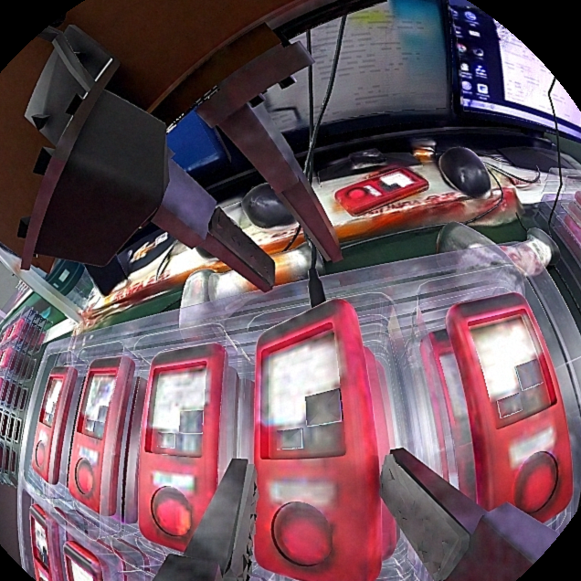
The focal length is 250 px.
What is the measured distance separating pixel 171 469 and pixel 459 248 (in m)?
0.237

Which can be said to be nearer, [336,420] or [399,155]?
[336,420]

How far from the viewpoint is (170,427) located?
104 mm

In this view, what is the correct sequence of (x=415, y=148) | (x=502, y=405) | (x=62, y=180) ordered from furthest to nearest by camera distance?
1. (x=415, y=148)
2. (x=502, y=405)
3. (x=62, y=180)

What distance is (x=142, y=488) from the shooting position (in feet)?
0.264

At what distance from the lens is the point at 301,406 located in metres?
0.088

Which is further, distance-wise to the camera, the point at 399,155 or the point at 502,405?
the point at 399,155

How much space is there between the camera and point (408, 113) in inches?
10.29

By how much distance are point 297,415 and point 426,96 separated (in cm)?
39.7

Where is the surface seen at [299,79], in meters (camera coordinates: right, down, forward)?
(0.015, -0.255, 0.226)

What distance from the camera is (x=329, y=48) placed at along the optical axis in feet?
0.628

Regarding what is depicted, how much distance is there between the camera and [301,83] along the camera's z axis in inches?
9.12

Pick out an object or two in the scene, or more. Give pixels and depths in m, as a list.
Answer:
- clear plastic tray (7, 386): 0.250 m
- black mouse (478, 180): 0.217 m

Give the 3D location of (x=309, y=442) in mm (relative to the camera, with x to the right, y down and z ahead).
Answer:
(7, 54, 78)

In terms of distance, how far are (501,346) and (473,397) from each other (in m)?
0.030

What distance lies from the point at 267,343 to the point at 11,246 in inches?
4.93

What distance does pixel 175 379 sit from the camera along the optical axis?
12.1 centimetres

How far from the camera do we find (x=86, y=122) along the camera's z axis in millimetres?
21
